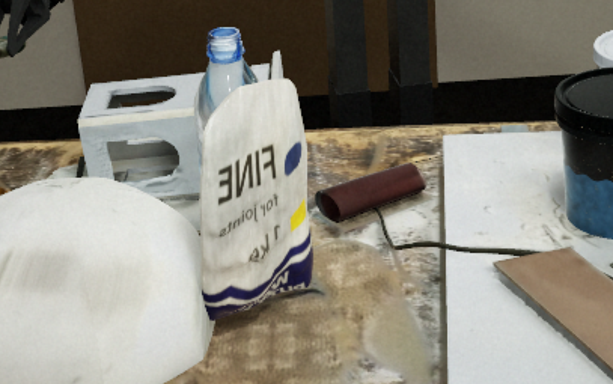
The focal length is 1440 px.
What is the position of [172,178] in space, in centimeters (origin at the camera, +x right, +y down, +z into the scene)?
(-13.7, -1.4, 147.4)

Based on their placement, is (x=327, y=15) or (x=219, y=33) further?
(x=327, y=15)

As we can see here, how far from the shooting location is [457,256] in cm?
127.5

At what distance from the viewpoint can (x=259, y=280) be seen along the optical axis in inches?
48.97

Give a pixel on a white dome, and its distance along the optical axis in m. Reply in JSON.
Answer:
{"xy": [42, 297], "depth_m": 1.140}

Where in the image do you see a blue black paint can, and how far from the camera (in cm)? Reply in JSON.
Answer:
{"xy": [597, 169], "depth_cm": 125.6}

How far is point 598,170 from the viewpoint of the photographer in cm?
125.6

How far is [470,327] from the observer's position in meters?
1.168

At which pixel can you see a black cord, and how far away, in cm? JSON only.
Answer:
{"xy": [491, 250], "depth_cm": 127.4}

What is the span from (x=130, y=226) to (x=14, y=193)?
12.2 centimetres

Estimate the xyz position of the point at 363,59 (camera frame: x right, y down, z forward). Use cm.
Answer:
(8.4, -19.4, 210.4)

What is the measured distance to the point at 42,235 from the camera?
1167mm

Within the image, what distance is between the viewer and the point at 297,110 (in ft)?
4.029

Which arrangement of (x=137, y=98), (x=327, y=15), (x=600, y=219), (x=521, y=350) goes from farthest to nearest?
(x=327, y=15), (x=137, y=98), (x=600, y=219), (x=521, y=350)

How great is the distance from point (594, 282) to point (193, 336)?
0.336 m

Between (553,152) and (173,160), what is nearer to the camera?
(553,152)

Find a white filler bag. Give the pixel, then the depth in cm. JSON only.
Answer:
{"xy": [255, 121], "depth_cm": 119.2}

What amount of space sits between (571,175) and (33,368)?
498mm

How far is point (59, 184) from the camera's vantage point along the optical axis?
1248 millimetres

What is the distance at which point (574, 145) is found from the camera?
126.6 cm
